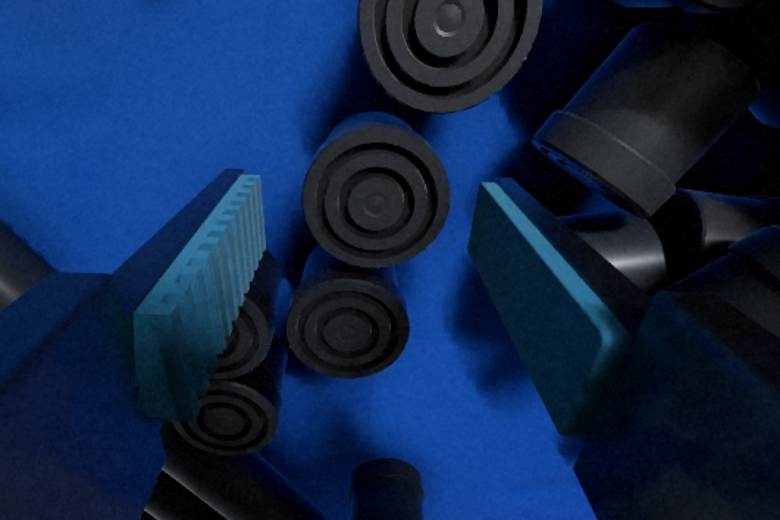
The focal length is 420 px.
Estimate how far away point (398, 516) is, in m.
0.160
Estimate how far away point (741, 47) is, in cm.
8.2
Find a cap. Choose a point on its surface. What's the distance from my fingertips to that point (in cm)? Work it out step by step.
Where the fingertips would meet: pixel (366, 213), depth: about 8.8 cm
Cap: pixel (385, 178), depth: about 8.9 cm
Forward = object depth - fingertip depth = 8.9 - 8.8 = 0.1 cm
Right of the fingertips: about 0.4 cm
Down from the fingertips: about -0.8 cm
Distance = sqrt(forward^2 + right^2 + down^2) = sqrt(0.1^2 + 0.4^2 + (-0.8)^2) = 0.9 cm
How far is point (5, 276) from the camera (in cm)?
11.6
